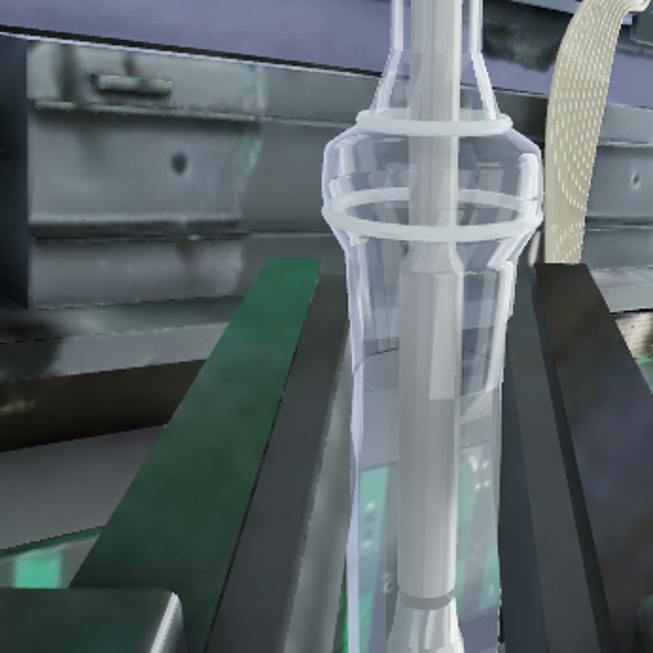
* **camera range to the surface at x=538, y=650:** 1.6 inches.
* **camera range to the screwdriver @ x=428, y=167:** 2.2 inches.
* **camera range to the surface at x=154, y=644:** 1.3 inches.
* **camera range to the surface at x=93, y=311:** 6.5 inches.
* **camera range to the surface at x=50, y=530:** 7.1 inches.
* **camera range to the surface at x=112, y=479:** 8.0 inches.
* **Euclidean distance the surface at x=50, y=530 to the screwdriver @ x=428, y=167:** 5.6 inches.
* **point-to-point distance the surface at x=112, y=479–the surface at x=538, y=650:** 6.7 inches.
